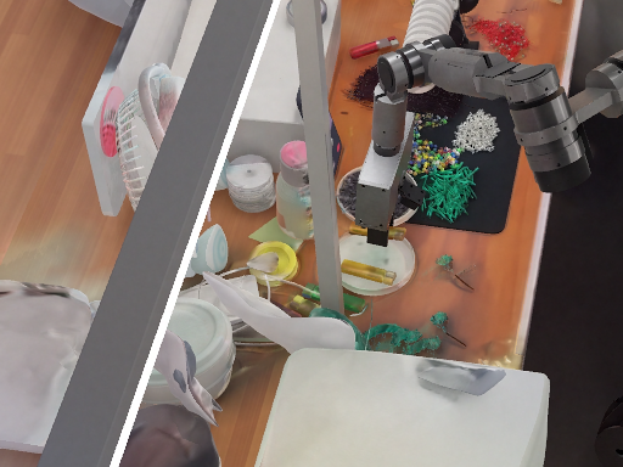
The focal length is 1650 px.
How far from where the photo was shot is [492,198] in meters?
2.346

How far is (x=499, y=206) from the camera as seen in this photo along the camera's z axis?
2336 millimetres

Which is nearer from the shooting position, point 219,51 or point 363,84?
point 219,51

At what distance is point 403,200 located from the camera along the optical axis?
218.5 cm

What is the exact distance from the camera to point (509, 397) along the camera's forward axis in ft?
6.478

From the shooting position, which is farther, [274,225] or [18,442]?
[274,225]

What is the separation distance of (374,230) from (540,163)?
473 mm

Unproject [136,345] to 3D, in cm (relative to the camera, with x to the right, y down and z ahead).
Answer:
(-13.0, 8.4, 122.5)

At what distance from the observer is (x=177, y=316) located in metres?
2.120

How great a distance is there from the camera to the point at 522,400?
6.461 ft

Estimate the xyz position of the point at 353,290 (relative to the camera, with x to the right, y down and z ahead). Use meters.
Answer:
(0.057, 0.077, 2.244)

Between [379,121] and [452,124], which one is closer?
[379,121]

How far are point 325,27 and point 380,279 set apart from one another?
424 mm

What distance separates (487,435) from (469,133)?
62.6cm

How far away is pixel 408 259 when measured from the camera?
7.472 ft

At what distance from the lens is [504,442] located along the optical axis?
1.931 meters

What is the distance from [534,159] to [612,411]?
110.6 centimetres
